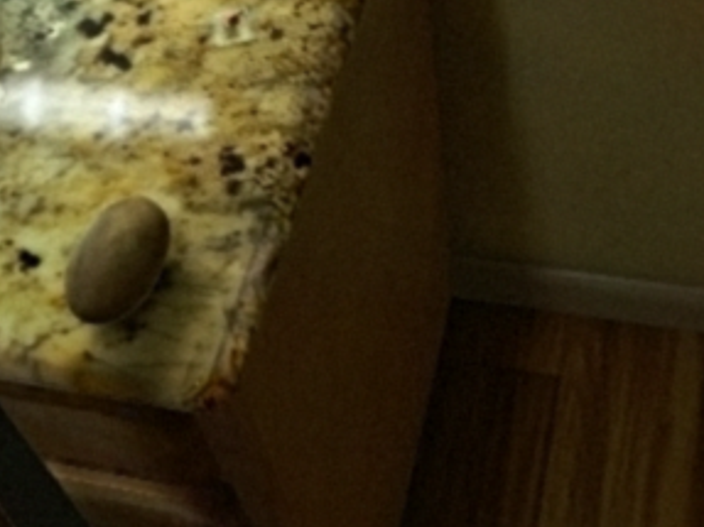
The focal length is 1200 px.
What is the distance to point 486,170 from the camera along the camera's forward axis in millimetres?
1529

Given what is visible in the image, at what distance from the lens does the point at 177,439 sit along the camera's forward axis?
0.80m

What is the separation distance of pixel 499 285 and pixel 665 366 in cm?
25.2

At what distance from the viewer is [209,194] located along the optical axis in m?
0.76

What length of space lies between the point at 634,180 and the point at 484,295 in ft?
1.13

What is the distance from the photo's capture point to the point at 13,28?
0.87 m

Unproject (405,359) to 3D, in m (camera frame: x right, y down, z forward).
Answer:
(0.065, 0.115, 1.461)

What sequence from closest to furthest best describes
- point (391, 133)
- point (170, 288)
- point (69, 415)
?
point (170, 288), point (69, 415), point (391, 133)

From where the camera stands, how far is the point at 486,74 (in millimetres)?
1380

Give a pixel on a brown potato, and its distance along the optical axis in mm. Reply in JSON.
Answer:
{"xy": [109, 270], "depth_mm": 683}

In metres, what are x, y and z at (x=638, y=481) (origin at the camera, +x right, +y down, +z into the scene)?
(0.372, 0.283, 1.584)

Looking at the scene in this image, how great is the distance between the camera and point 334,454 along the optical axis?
1146 mm

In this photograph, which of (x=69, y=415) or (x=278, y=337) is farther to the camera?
(x=278, y=337)

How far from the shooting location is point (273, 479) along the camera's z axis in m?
0.94

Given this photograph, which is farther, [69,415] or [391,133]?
[391,133]

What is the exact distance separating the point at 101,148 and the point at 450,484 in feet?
3.10

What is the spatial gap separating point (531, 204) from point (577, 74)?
26.0 cm

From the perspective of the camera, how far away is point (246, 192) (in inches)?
29.89
